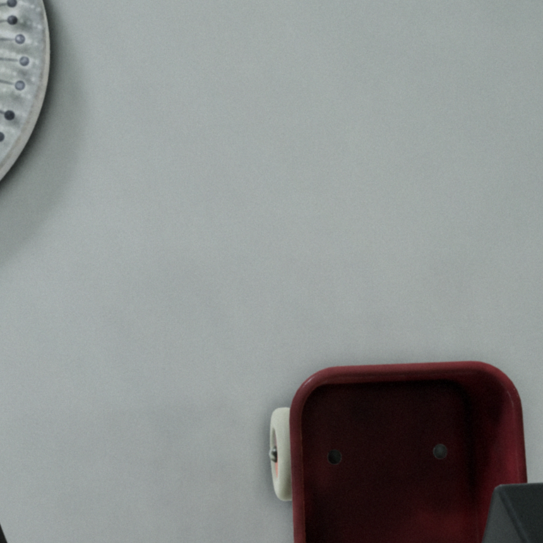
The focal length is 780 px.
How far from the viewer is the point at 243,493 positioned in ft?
0.643

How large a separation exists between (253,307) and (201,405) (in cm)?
2.8

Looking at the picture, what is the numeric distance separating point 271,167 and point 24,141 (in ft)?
0.206

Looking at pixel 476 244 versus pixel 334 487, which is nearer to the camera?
pixel 334 487

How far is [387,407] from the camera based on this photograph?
7.03 inches

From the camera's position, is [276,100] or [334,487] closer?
[334,487]

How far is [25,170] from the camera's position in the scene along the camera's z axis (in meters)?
0.197

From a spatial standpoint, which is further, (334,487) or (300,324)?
(300,324)

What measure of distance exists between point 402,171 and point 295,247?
0.036 meters

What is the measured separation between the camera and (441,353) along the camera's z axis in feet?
0.673

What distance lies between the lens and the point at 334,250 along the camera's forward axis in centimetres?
20.4

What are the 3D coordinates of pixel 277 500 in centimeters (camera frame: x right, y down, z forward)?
(0.2, 5.8, 19.7)

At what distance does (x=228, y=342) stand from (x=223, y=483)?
3.5cm

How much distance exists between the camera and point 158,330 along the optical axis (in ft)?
0.648

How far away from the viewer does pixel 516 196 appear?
211 millimetres

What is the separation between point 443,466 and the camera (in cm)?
17.9

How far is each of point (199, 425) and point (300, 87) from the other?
0.303ft

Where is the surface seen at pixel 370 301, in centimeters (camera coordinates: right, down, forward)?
(2.6, 0.8, 20.4)

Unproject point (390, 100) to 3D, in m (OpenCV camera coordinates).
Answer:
(0.032, -0.046, 0.210)

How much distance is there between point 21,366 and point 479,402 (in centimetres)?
11.0

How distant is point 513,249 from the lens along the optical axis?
210mm
